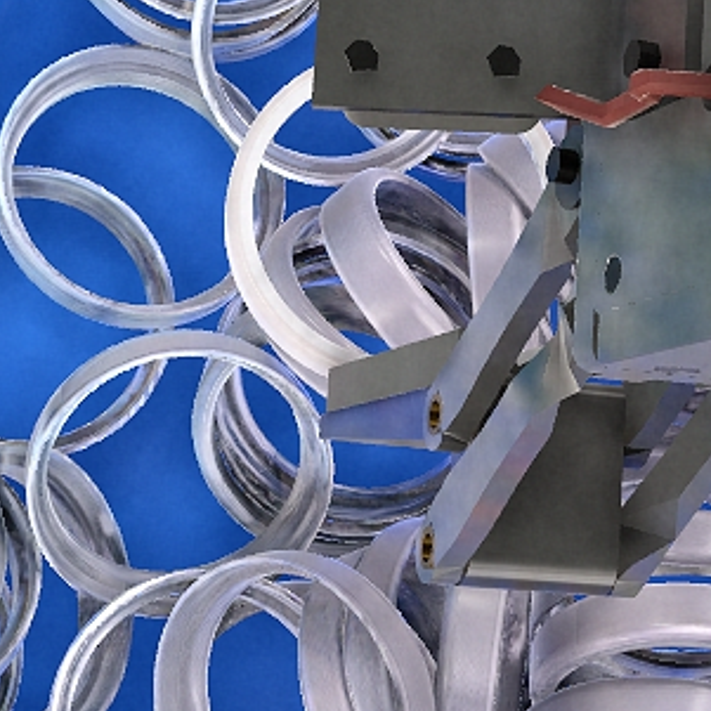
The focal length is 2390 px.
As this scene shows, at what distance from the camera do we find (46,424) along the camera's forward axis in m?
0.45

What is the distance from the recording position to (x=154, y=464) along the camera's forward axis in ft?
1.62

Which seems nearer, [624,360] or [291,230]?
[624,360]

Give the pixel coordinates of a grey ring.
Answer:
(183, 693)

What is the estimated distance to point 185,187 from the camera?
1.645ft

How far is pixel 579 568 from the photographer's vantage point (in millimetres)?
331

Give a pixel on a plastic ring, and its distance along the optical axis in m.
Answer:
[312, 343], 0.399 m

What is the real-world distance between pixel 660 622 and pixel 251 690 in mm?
97

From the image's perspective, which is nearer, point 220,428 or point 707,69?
point 707,69

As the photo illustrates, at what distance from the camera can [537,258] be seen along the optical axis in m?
0.30

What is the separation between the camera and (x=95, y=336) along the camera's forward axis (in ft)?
1.63

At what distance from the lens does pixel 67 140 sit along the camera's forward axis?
0.50m

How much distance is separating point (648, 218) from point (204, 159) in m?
0.25

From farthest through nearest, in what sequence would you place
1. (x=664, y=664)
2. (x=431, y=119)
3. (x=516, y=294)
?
1. (x=664, y=664)
2. (x=516, y=294)
3. (x=431, y=119)

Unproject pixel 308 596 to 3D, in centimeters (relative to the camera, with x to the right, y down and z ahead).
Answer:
(-0.9, 4.6, 45.6)

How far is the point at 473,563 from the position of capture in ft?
1.07

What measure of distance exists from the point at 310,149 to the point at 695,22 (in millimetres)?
257

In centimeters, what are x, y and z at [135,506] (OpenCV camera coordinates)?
(-4.5, 3.1, 49.2)

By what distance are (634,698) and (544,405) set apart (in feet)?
0.50
